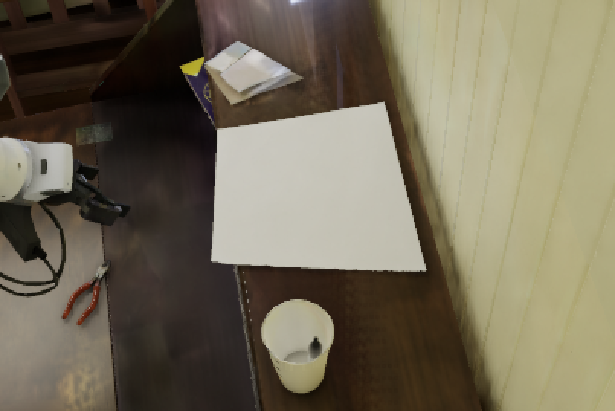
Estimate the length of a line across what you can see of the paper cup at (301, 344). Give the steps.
True size ≈ 8.7 cm
Edge pixels: (271, 358), (333, 330)
Size in pixels = √((333 - 271)² + (358 - 330)²) = 68 px
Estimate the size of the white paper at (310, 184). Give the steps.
True size ≈ 27.3 cm
Edge pixels: (215, 181), (405, 187)
Size in pixels = √((405 - 215)² + (187 - 181)²) = 190 px
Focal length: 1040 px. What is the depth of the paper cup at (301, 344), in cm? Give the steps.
Depth = focal length × true size / size in pixels = 1040 × 8.7 / 68 = 133.1 cm
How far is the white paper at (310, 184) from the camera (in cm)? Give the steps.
Depth = focal length × true size / size in pixels = 1040 × 27.3 / 190 = 149.4 cm
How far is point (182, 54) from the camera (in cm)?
190.3
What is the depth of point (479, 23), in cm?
109.7
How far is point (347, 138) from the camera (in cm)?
153.6
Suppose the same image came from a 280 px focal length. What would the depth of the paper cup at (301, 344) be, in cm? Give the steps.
Depth = focal length × true size / size in pixels = 280 × 8.7 / 68 = 35.8 cm
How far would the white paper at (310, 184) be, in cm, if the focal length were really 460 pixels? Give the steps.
Depth = focal length × true size / size in pixels = 460 × 27.3 / 190 = 66.1 cm
